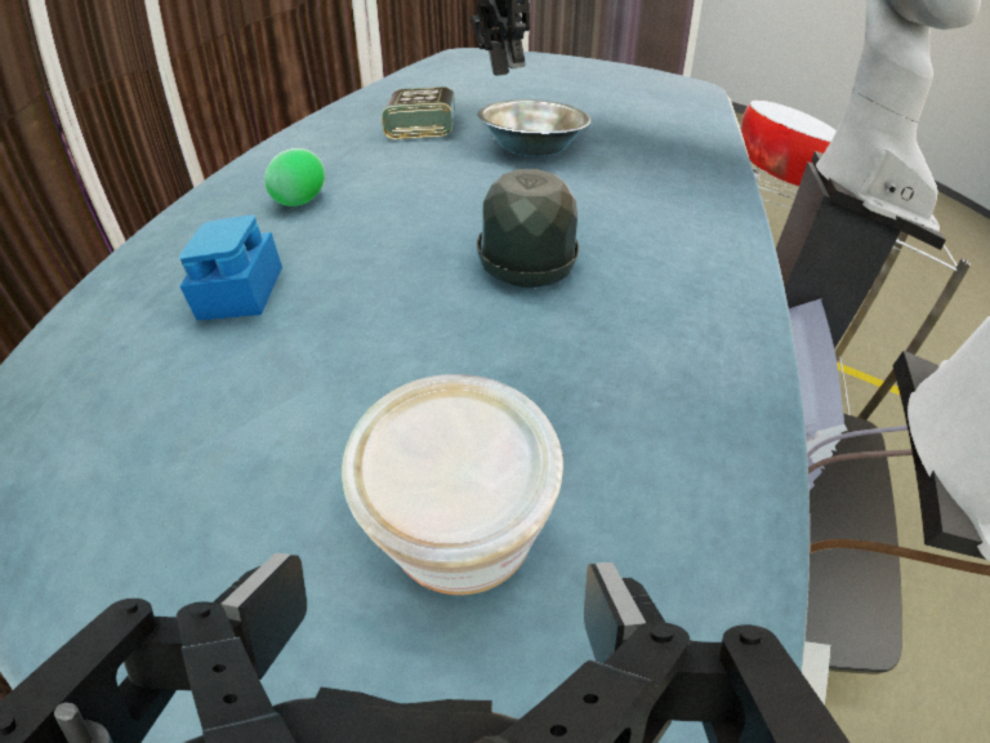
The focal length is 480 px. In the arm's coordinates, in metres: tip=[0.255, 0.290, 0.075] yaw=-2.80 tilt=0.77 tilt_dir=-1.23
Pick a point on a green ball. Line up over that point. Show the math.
Green ball: pixel (297, 167)
Spot straight below the gripper: (459, 631)
Offset right in the picture ≈ -0.180 m
Offset up in the picture ≈ 0.388 m
Picture right, in the arm's axes = (cos(yaw), sin(yaw)) = (cos(-2.80), sin(-2.80)) = (-0.942, -0.335)
Picture up, in the arm's axes = (-sin(yaw), cos(yaw)) = (0.335, -0.942)
Move = offset right × picture right + offset up × picture up = -0.180 × (-0.942, -0.335) + 0.388 × (0.335, -0.942) = (0.300, -0.305) m
Target = tip + move = (0.255, 0.290) + (0.300, -0.305) = (0.555, -0.015) m
Distance to move = √(0.300² + (-0.305)²) = 0.428 m
Lined up to begin with (within 0.02 m)? 0.428 ≥ 0.02, so no
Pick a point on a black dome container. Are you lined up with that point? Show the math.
Black dome container: pixel (518, 235)
Spot straight below the gripper: (459, 631)
Offset right in the picture ≈ 0.032 m
Offset up in the picture ≈ 0.246 m
Picture right, in the arm's axes = (cos(yaw), sin(yaw)) = (cos(-2.80), sin(-2.80)) = (-0.942, -0.335)
Picture up, in the arm's axes = (-sin(yaw), cos(yaw)) = (0.335, -0.942)
Move = offset right × picture right + offset up × picture up = 0.032 × (-0.942, -0.335) + 0.246 × (0.335, -0.942) = (0.052, -0.242) m
Target = tip + move = (0.255, 0.290) + (0.052, -0.242) = (0.307, 0.048) m
Distance to move = √(0.052² + (-0.242)²) = 0.248 m
Lined up (within 0.02 m)? 0.248 ≥ 0.02, so no
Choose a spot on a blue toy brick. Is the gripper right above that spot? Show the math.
Blue toy brick: pixel (228, 272)
Spot straight below the gripper: (459, 631)
Offset right in the picture ≈ -0.182 m
Offset up in the picture ≈ 0.222 m
Picture right, in the arm's axes = (cos(yaw), sin(yaw)) = (cos(-2.80), sin(-2.80)) = (-0.942, -0.335)
Picture up, in the arm's axes = (-sin(yaw), cos(yaw)) = (0.335, -0.942)
Move = offset right × picture right + offset up × picture up = -0.182 × (-0.942, -0.335) + 0.222 × (0.335, -0.942) = (0.246, -0.148) m
Target = tip + move = (0.255, 0.290) + (0.246, -0.148) = (0.501, 0.142) m
Distance to move = √(0.246² + (-0.148)²) = 0.287 m
Lined up (within 0.02 m)? 0.287 ≥ 0.02, so no
